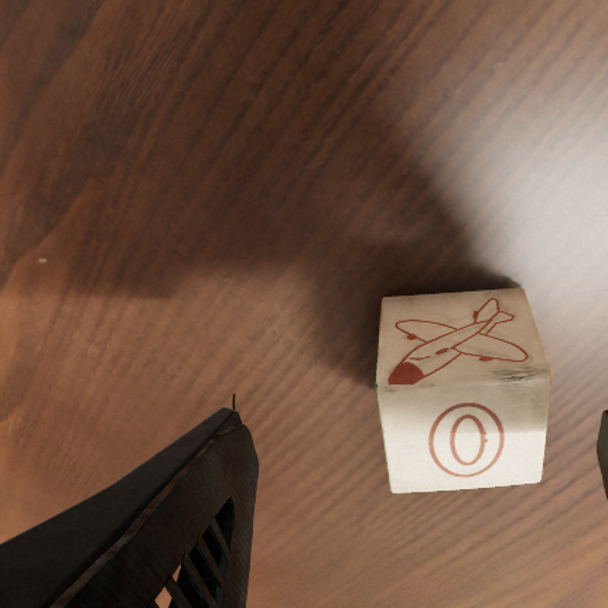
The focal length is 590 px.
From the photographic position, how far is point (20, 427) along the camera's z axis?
169mm

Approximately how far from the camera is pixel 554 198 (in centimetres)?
10.6

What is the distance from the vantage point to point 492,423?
0.100 m

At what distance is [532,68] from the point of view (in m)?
0.093

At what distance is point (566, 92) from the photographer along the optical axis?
94mm

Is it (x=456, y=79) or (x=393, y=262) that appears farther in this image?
(x=393, y=262)

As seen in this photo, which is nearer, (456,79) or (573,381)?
(456,79)

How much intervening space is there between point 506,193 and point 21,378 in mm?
137

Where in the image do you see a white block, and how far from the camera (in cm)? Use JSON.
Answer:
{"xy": [441, 427], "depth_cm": 10.2}

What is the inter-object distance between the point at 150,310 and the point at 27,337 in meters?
0.041

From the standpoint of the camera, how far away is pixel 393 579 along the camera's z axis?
0.181m

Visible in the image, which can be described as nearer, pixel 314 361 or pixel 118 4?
pixel 118 4

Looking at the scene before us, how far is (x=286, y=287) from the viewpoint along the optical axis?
0.126 metres

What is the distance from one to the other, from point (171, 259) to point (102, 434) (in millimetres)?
66

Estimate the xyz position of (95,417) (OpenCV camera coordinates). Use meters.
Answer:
(-0.059, 0.033, 0.159)

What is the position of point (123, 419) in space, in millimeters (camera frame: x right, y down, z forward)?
(-50, 32, 157)

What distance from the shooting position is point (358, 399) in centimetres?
14.0

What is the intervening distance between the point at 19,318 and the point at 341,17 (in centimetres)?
11.0
